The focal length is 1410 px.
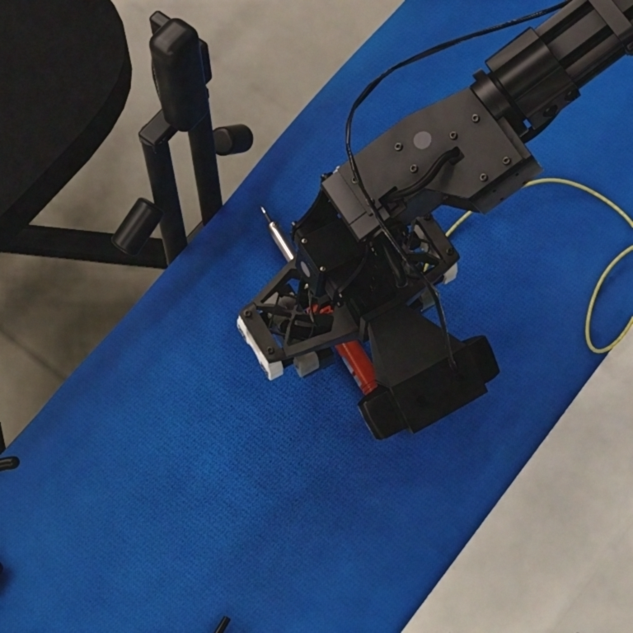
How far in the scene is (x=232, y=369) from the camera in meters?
1.040

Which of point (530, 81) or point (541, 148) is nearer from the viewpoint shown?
point (530, 81)

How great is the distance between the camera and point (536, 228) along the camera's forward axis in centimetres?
108.7

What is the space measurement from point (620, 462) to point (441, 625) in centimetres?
17.4

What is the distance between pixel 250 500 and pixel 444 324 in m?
0.258

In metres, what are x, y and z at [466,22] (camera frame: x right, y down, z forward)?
(0.124, -0.243, 1.162)

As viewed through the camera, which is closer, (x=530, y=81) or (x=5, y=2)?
(x=530, y=81)

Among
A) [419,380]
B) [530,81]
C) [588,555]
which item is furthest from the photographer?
[588,555]

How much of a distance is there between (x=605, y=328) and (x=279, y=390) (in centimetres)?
24.9

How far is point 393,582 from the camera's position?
3.209ft

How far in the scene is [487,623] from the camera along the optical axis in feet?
3.120

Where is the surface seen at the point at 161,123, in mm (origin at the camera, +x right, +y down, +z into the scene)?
(-103, -129, 936)

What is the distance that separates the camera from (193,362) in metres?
1.043

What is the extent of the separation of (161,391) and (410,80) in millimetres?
329

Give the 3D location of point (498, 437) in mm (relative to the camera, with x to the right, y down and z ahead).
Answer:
(132, 88, 1020)

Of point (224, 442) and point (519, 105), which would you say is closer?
point (519, 105)

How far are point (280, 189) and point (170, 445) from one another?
0.223 metres

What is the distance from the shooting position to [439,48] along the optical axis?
81.6cm

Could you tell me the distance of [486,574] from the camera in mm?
964

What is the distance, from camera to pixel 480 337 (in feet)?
2.883

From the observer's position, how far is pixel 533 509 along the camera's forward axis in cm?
98.2

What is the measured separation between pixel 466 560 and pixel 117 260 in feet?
3.029

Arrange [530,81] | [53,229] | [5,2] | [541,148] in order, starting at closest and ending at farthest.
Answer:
[530,81], [541,148], [5,2], [53,229]
